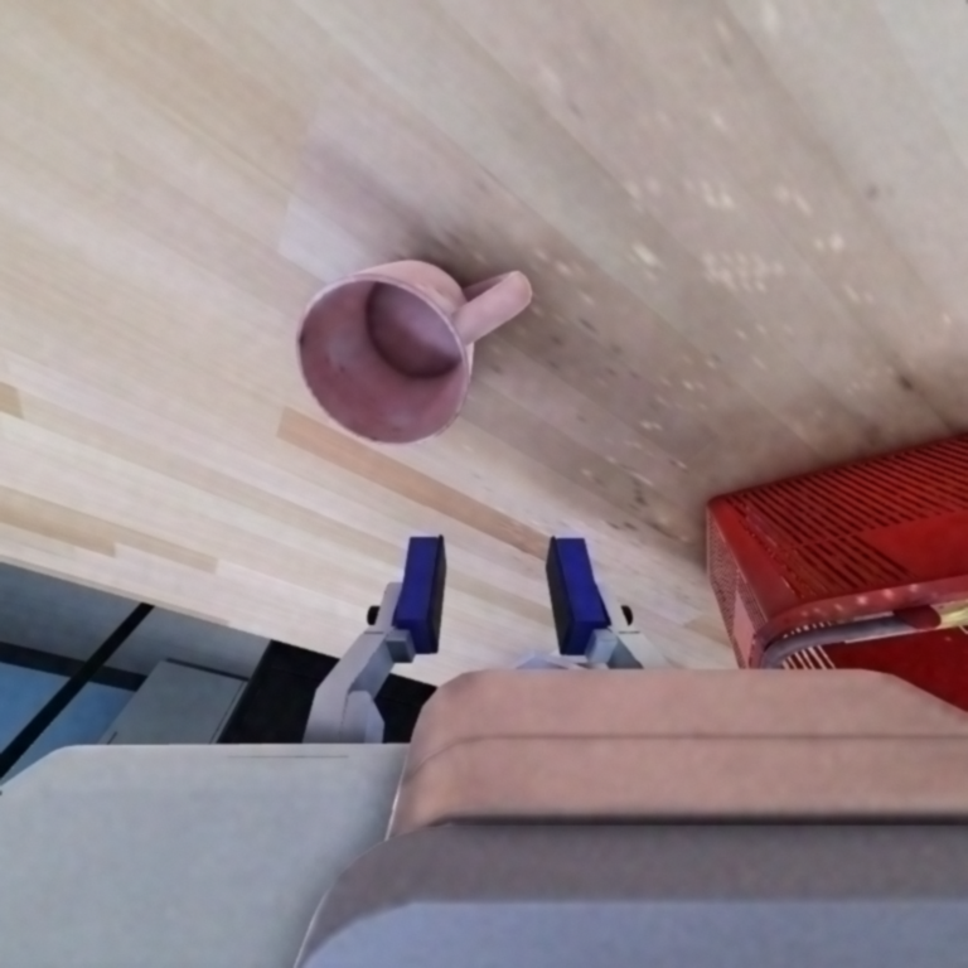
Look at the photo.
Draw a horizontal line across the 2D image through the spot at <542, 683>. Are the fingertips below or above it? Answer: above
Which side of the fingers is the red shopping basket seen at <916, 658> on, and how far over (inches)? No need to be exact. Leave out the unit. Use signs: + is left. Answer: -15
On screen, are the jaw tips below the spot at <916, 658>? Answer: no
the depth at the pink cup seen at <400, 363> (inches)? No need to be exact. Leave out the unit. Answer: 10
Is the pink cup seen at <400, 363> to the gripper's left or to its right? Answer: left
